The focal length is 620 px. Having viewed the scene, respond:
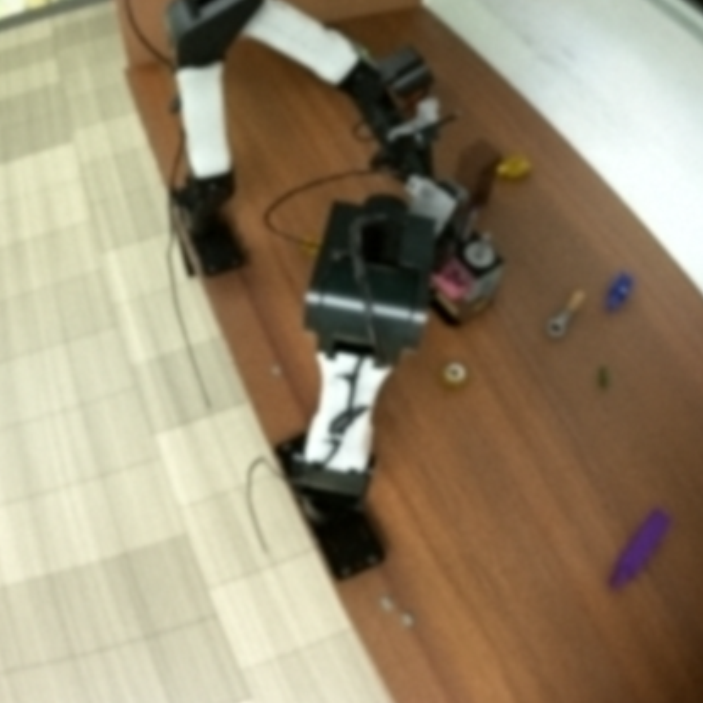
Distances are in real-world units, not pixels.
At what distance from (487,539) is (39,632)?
116.6 cm

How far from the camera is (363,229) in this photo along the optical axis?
1.743ft

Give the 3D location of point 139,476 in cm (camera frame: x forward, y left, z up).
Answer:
(154.6, 54.6, -34.8)

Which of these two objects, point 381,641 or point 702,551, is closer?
point 381,641

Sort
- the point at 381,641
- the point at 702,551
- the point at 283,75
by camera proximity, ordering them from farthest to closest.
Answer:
the point at 283,75, the point at 702,551, the point at 381,641

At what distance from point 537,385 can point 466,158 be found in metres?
0.39

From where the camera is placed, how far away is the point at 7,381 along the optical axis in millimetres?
1626

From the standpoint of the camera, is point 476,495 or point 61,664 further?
point 61,664

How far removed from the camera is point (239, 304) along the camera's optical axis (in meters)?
0.95

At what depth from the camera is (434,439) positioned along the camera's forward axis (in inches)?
34.01

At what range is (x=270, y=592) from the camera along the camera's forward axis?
1439mm

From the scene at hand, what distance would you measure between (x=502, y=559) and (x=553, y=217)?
625 millimetres

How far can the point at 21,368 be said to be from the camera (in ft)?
5.42

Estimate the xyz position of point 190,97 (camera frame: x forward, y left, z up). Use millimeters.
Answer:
(723, 208, 324)

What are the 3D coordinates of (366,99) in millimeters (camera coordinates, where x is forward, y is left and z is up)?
(823, -25, 357)

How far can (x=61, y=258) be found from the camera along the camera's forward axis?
6.078 feet

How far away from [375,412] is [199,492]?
0.84m

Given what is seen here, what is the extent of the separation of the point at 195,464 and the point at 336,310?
48.61 inches

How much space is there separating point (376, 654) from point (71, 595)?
3.288 feet

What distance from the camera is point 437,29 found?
1372 mm

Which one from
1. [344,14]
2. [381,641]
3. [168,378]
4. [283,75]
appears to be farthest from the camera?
[168,378]

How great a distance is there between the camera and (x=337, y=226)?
1.611 feet

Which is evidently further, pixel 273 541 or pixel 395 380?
pixel 273 541
